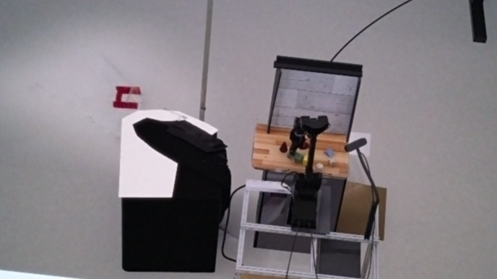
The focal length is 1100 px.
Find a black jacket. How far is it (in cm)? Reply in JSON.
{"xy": [194, 143], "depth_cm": 456.7}
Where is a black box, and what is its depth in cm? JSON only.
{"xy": [160, 207], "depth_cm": 444.2}
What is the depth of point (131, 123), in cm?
467.8
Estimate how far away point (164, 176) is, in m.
4.48
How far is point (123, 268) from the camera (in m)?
4.73
